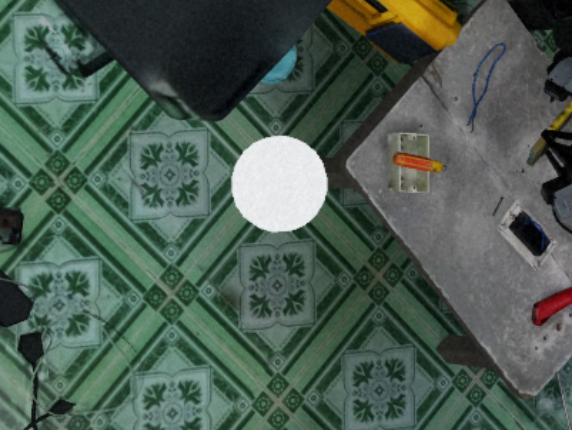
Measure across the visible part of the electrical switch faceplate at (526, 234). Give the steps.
Actual span ≈ 6.4 cm
Edges: (513, 247), (539, 222)
Apparent span = sqrt((539 - 513)^2 + (247 - 222)^2) = 36 px
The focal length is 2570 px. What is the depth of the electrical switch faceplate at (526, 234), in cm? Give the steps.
Distance from the camera = focal length * actual span / apparent span = 2570 * 6.4 / 36 = 456.9 cm
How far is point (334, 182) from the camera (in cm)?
456.5
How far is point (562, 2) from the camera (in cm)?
465.3
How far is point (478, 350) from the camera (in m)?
4.725
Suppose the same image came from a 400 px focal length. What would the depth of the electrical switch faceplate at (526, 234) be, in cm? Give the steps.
Distance from the camera = focal length * actual span / apparent span = 400 * 6.4 / 36 = 71.1 cm
